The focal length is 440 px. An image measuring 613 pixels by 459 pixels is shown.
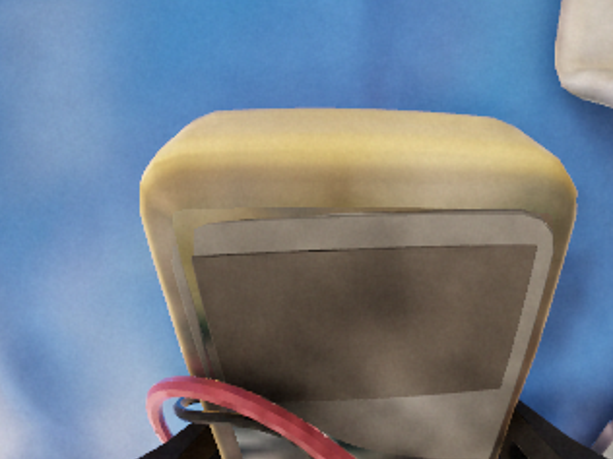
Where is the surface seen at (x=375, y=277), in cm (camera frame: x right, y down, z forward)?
(1.2, 0.8, 7.2)

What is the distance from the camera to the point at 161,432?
0.387 feet

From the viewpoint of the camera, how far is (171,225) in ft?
0.231

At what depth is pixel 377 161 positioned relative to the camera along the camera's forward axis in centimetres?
6.8

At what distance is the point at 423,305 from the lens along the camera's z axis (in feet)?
0.245

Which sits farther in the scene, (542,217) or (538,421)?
(538,421)

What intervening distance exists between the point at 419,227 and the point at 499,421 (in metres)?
0.059

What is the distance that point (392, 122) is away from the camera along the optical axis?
8.2 centimetres

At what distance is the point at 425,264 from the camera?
0.232ft

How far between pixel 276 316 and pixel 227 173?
0.027m

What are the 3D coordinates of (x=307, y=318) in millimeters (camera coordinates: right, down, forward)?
(0, 16, 77)

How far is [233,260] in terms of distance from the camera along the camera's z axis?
0.072 meters

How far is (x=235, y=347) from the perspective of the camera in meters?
0.081

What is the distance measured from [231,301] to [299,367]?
0.020 m

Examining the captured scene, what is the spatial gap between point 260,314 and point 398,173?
0.035 metres

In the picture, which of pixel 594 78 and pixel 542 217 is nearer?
pixel 542 217

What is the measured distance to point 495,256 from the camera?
0.069m

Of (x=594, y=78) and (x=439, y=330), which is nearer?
(x=439, y=330)

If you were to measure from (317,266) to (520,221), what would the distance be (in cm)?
3.5

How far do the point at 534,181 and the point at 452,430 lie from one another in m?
0.063

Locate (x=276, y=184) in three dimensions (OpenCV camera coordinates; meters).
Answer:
(-0.005, -0.007, 0.068)
